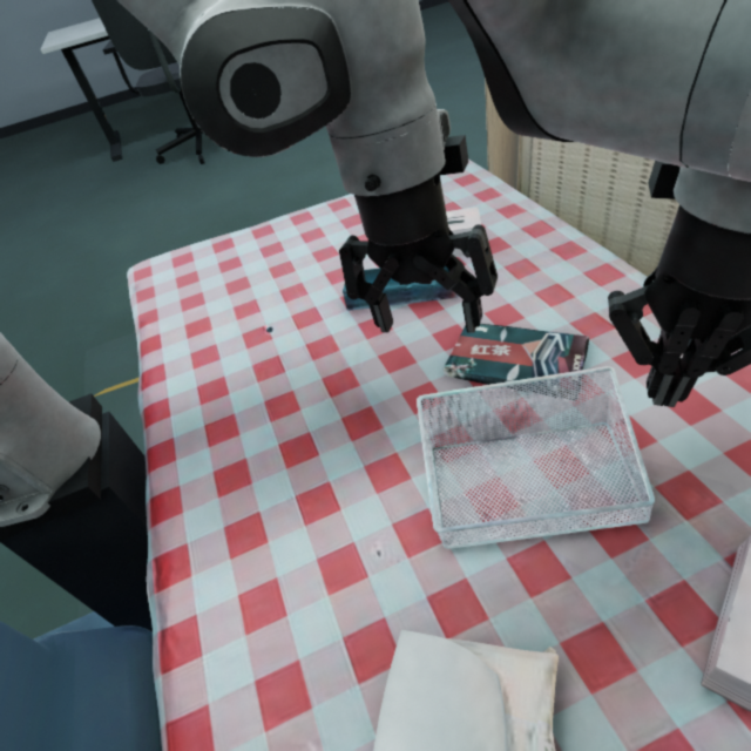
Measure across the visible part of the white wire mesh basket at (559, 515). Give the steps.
Physical size ≈ 14.9 cm
Edge pixels: (524, 379), (547, 536)
Size in the image = √((547 − 524)² + (536 − 379)²) = 159 px
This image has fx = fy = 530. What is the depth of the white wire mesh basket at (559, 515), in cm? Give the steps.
Depth = focal length × physical size / size in the image = 530 × 14.9 / 159 = 49.7 cm
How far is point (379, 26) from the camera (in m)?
0.348
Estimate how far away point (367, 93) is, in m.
0.374
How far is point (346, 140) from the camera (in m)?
0.400
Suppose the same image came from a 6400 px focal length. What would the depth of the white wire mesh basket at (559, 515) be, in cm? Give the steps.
Depth = focal length × physical size / size in the image = 6400 × 14.9 / 159 = 599.7 cm
